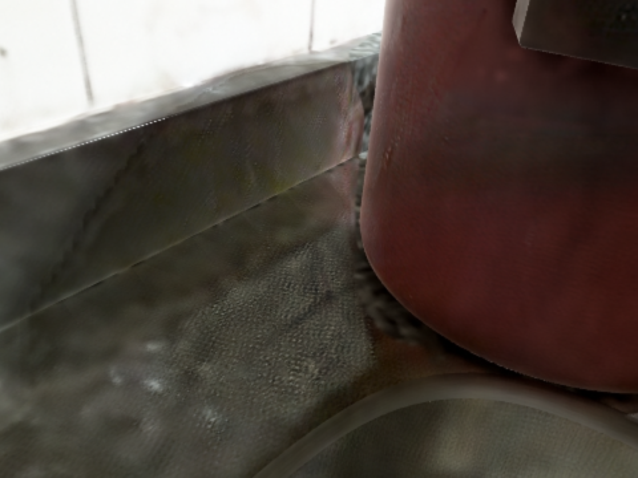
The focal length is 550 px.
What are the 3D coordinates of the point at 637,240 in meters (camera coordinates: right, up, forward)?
(0.106, -0.001, 0.185)

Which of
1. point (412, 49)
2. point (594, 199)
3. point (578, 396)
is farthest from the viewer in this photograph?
point (578, 396)

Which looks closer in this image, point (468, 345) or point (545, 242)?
point (545, 242)

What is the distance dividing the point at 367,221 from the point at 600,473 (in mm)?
155

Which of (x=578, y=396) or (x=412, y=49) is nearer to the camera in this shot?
(x=412, y=49)

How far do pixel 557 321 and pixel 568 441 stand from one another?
7.2cm

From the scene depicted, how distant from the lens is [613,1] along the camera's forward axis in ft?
0.435

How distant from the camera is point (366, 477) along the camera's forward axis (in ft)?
0.826

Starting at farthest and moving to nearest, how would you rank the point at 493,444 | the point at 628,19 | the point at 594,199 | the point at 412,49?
the point at 493,444
the point at 412,49
the point at 594,199
the point at 628,19

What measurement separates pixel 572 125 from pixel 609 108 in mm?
11

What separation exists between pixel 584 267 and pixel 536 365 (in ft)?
0.171

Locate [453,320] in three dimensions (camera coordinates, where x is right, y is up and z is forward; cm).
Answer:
(5.8, -3.5, 23.9)

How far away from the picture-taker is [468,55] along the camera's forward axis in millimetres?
188

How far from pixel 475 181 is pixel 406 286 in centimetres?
6.9

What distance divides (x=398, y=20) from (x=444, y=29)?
3.4 cm

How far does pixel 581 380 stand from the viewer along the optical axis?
22.5 cm

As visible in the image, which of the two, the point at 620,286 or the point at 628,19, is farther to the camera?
the point at 620,286

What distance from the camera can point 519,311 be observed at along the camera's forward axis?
0.714ft

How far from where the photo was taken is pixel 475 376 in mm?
243

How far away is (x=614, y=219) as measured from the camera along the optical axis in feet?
0.602

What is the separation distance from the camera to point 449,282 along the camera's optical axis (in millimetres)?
232

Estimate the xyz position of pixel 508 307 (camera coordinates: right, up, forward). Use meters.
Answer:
(0.075, -0.027, 0.219)

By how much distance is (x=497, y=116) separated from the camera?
0.188 m
